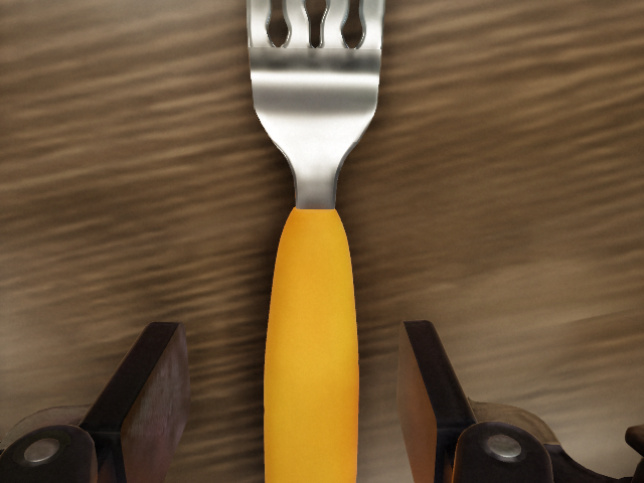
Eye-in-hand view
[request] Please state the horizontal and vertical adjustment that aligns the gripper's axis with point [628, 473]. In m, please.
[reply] Right: 0.085 m, then down: 0.040 m
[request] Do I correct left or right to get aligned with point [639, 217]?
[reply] Right
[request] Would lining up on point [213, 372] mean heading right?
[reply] No
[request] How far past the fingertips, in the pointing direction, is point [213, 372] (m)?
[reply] 0.012 m
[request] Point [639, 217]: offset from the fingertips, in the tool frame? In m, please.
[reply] Right: 0.077 m, then up: 0.027 m, then forward: 0.012 m
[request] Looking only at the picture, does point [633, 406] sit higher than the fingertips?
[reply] No
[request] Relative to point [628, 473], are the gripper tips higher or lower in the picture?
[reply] Higher
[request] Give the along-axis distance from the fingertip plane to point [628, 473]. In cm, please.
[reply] 1.0 cm
